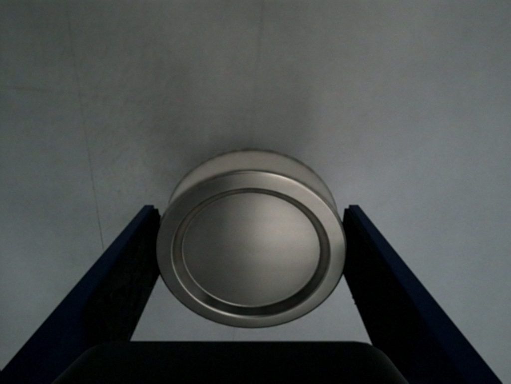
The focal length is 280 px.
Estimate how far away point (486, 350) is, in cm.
23.6
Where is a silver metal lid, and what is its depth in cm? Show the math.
Pixel: (246, 250)
Edge pixels: (158, 271), (336, 208)
Span in the image = sqrt((336 - 158)**2 + (271 - 208)**2) = 189 px
Real span ~ 6.8 cm
Distance from the camera = focal length * real span / span in the image = 280 * 6.8 / 189 = 10.1 cm
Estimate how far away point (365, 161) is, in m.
0.166
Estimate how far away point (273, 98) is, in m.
0.151
